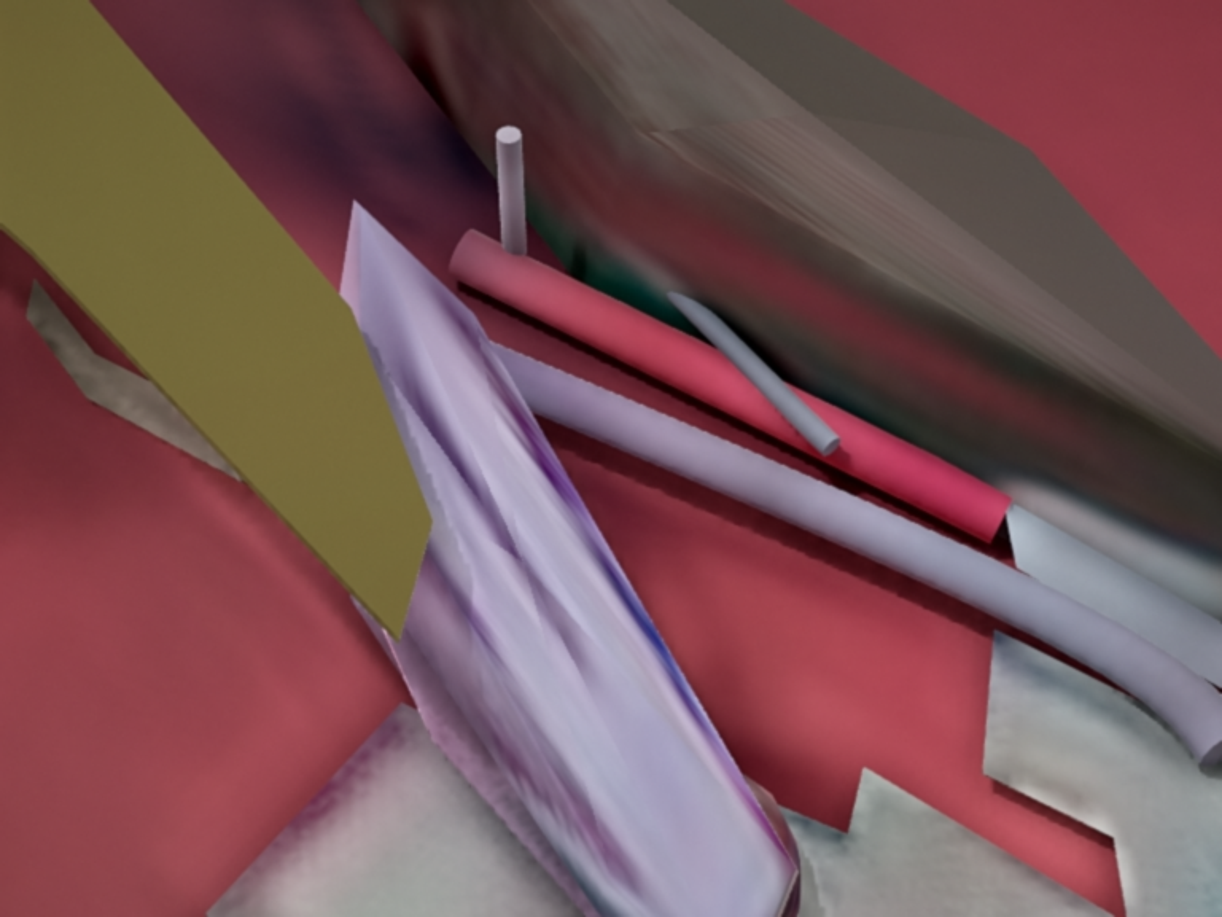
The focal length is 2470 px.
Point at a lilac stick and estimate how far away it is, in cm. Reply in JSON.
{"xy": [949, 562], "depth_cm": 57.5}
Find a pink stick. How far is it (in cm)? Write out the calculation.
Position in the image: (890, 468)
Edges: (455, 249), (1002, 519)
Span in pixels = sqrt((1002 - 455)^2 + (519 - 249)^2) = 610 px
Real span: about 15.1 cm
Distance from the camera = focal length * real span / span in pixels = 2470 * 15.1 / 610 = 61.1 cm
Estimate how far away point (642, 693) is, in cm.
51.3
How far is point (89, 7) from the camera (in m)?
0.577
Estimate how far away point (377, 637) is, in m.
0.554
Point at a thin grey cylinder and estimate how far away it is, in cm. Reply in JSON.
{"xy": [783, 405], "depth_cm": 59.9}
